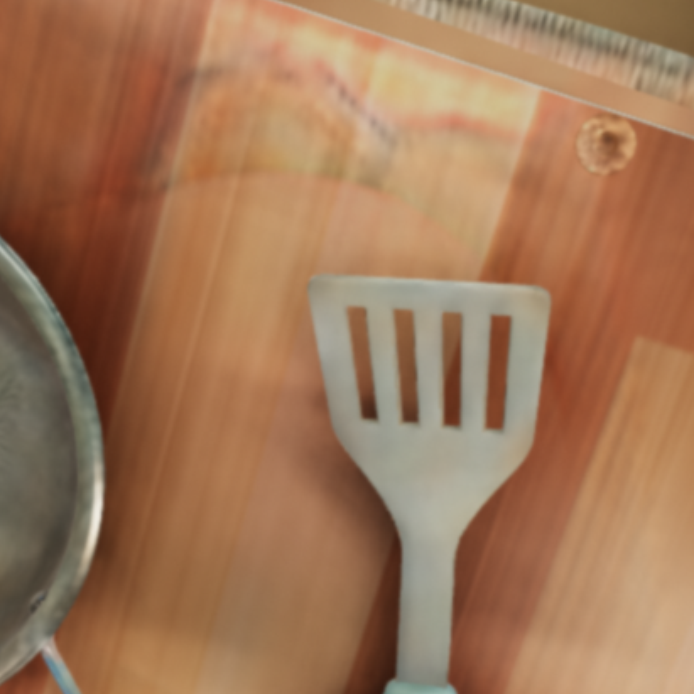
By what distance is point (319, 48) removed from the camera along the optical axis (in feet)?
0.506

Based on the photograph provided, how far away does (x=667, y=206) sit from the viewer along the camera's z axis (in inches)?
5.88

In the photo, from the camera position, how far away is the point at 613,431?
155 mm

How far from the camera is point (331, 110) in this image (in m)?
0.155

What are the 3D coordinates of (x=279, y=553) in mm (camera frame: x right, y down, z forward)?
(-13, 40, 166)

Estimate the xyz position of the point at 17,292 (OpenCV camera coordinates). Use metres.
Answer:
(-0.049, -0.008, 0.135)

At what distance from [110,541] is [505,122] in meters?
0.108

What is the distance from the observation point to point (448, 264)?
15.5cm

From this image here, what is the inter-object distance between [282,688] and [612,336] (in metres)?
0.094

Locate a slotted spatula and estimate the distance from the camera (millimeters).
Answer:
[448, 478], 141 millimeters

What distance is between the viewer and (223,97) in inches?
6.19

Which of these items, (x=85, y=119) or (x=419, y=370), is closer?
(x=419, y=370)

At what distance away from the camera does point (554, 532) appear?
0.519 feet

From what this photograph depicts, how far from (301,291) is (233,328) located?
0.014 meters

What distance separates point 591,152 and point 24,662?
12.7 cm

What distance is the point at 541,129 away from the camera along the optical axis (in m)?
0.151

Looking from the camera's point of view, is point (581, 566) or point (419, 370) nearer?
point (419, 370)
